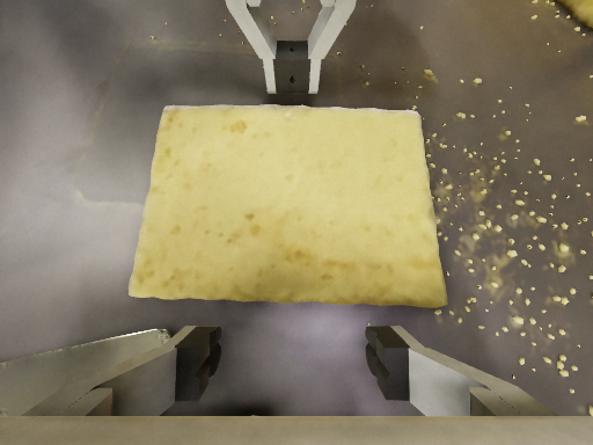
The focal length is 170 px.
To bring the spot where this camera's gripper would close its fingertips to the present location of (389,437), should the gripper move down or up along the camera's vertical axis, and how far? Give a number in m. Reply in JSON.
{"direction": "up", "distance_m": 0.021}

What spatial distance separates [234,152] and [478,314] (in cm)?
15.4

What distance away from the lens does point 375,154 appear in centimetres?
9.5

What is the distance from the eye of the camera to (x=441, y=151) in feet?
0.357

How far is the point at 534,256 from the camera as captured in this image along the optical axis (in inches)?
3.77

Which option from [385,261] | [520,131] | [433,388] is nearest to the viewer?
[433,388]

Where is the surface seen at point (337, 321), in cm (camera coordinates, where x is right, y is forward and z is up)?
(2.1, 8.9, -5.1)

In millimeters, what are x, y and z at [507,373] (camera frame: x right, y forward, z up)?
(103, 85, -74)

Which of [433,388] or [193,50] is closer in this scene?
[433,388]

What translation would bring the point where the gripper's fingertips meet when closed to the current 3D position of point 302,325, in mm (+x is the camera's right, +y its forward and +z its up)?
(5, 10, 1)

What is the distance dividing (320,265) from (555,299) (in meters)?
0.125

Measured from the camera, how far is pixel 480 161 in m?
0.107

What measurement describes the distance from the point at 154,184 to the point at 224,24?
136 mm

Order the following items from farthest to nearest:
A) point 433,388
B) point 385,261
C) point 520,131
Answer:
1. point 520,131
2. point 385,261
3. point 433,388

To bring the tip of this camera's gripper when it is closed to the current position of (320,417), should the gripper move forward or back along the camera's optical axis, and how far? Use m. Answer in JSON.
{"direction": "back", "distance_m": 0.049}

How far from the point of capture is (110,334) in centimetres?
8.8

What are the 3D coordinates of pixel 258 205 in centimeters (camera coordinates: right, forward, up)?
(-1.9, 8.9, 0.9)

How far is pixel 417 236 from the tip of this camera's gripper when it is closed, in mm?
78

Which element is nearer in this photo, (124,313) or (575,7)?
(124,313)

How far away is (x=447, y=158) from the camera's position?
108mm

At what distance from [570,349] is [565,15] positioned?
0.235 meters

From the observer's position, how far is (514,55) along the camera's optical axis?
0.407 feet

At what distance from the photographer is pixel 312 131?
0.318ft

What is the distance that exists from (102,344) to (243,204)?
0.098m

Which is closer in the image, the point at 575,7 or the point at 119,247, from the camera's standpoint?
the point at 119,247

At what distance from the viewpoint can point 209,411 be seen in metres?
0.082

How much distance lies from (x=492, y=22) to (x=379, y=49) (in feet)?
0.300
